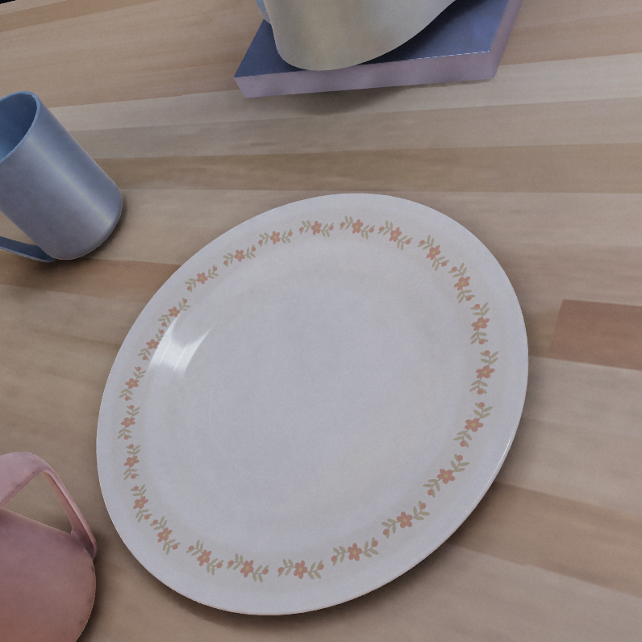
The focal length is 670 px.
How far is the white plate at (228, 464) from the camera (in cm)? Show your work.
Actual size ~ 24.9 cm
Edge pixels: (146, 569), (477, 238)
Size in the image = sqrt((477 - 146)**2 + (569 - 238)**2) = 468 px
Depth = focal length * actual size / size in the image = 670 * 24.9 / 468 = 35.6 cm
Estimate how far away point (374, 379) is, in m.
0.36
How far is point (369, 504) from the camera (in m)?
0.33
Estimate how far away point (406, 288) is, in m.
0.38
